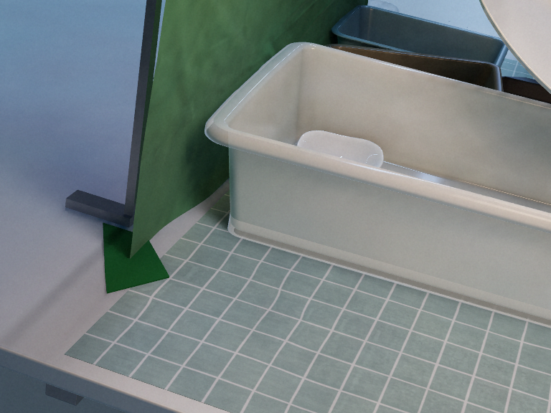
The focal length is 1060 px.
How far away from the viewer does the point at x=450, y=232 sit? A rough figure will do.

4 ft

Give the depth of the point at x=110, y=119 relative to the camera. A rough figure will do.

5 ft

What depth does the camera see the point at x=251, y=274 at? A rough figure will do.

4 ft

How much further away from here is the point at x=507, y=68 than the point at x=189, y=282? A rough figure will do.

3 ft

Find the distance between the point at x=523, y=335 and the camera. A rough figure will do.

4 ft

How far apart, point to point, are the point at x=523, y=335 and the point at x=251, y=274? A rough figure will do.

1 ft

